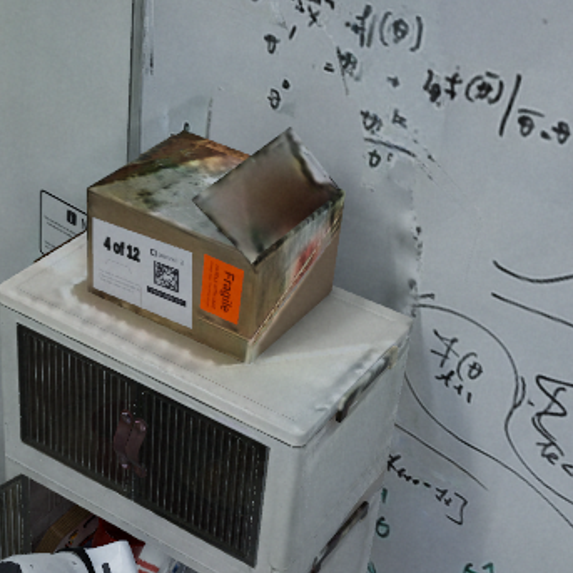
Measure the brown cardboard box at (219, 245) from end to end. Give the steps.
True size ~ 32.4 cm
Edges: (86, 245), (338, 245)
Apparent size = 338 - 86 = 252 px
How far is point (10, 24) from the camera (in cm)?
198.3
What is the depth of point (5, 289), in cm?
156.0
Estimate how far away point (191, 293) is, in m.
1.470
